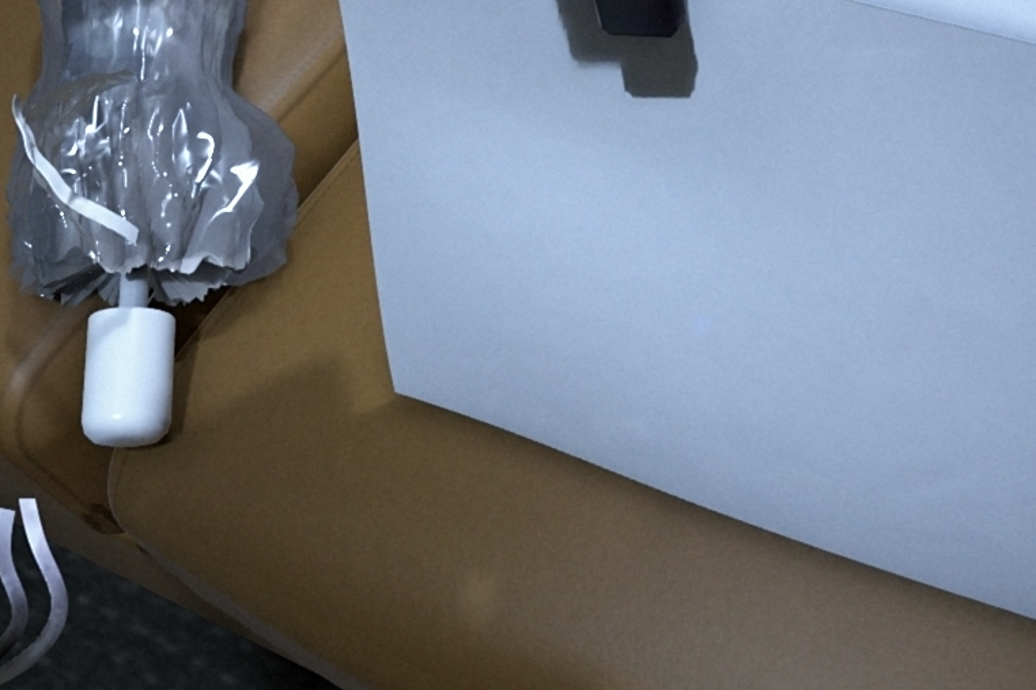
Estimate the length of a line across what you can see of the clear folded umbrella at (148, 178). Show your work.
Real span ≈ 12.0 cm
Opposite edges: (9, 178), (293, 178)
Span in pixels = 293 - 9 = 284 px
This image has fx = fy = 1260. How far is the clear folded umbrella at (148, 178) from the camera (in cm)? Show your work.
Distance from the camera = focal length * real span / span in pixels = 1260 * 12.0 / 284 = 53.2 cm
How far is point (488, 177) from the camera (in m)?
0.43
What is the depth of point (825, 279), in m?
0.38
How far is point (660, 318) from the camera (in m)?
0.42
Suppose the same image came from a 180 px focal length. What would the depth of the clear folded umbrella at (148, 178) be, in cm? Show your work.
Distance from the camera = focal length * real span / span in pixels = 180 * 12.0 / 284 = 7.6 cm
